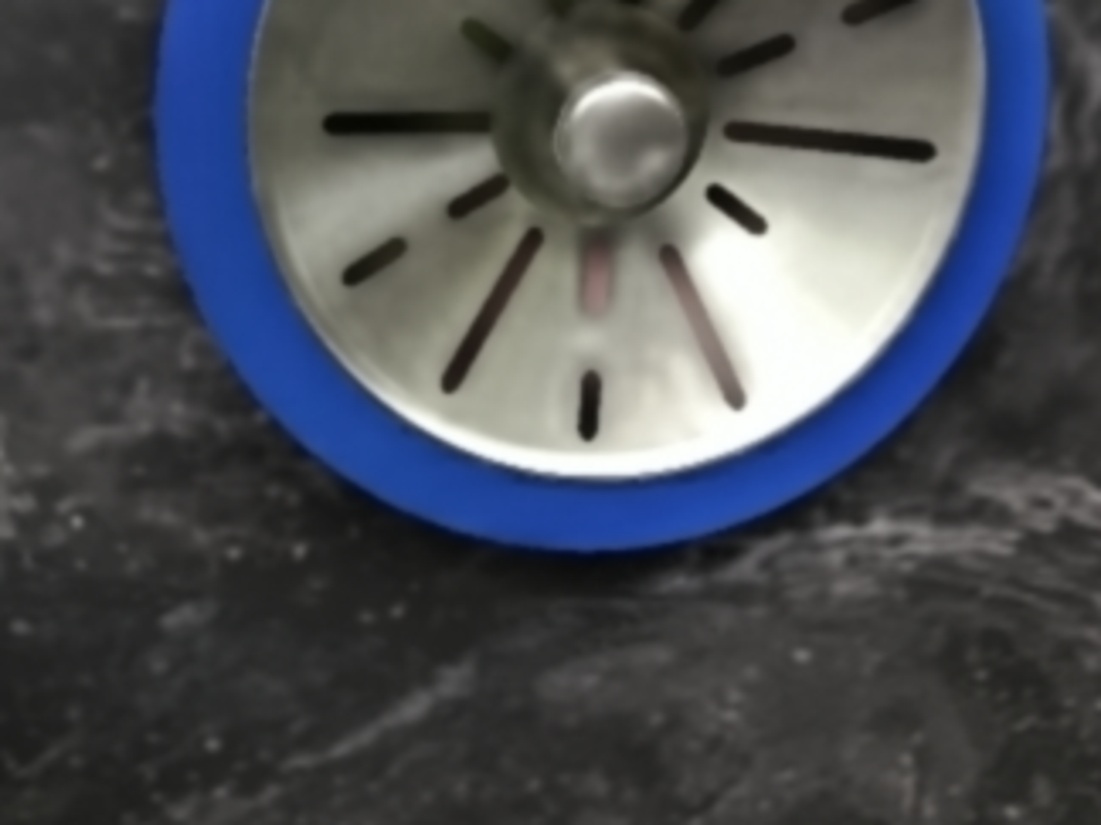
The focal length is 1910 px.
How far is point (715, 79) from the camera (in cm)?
23.3
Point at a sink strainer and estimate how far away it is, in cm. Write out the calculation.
Pixel: (603, 96)
Endpoints: (244, 145), (982, 145)
Apparent size = 982 - 244 = 738 px
Physical size ≈ 8.5 cm
Distance from the camera = focal length · physical size / apparent size = 1910 · 8.5 / 738 = 22.0 cm
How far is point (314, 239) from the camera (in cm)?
22.9
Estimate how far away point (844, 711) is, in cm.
27.5
